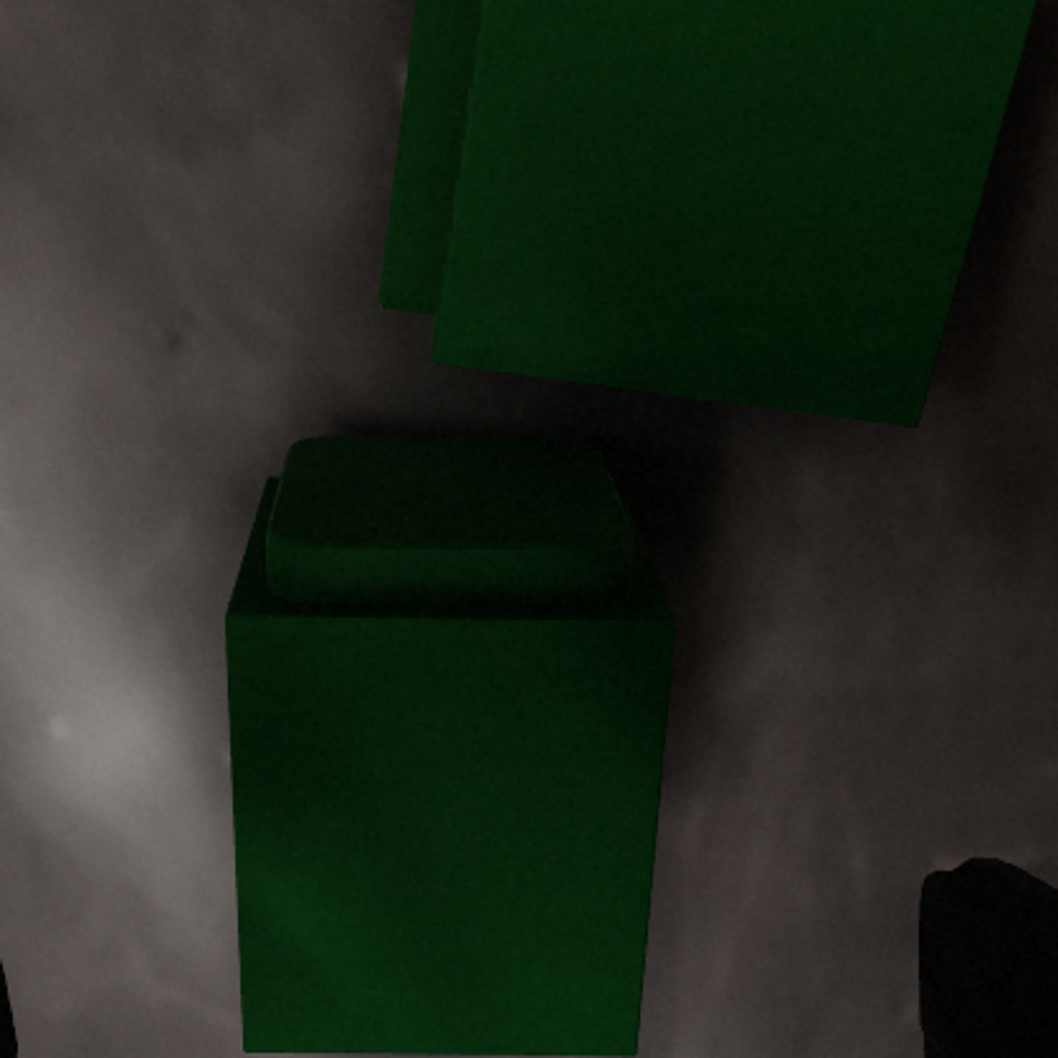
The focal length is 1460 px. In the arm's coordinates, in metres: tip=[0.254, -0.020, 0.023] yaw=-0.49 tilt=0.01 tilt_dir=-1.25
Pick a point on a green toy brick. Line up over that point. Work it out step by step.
Green toy brick: pixel (459, 831)
Spot straight below the gripper: (450, 863)
Offset right in the image: about 0.000 m
Offset up in the image: about 0.002 m
Image right, in the arm's axes = (cos(yaw), sin(yaw)) = (cos(-0.49), sin(-0.49)) = (0.882, -0.471)
Image up, in the arm's axes = (-sin(yaw), cos(yaw)) = (0.471, 0.882)
Move = offset right * image right + offset up * image up = 0.000 * (0.882, -0.471) + 0.002 * (0.471, 0.882) = (0.001, 0.002) m
New position = tip + move = (0.254, -0.020) + (0.001, 0.002) = (0.255, -0.018) m
Length of the move = sqrt(0.001^2 + 0.002^2) = 0.002 m
Lined up to begin with (within 0.02 m)? 0.002 < 0.02, so yes
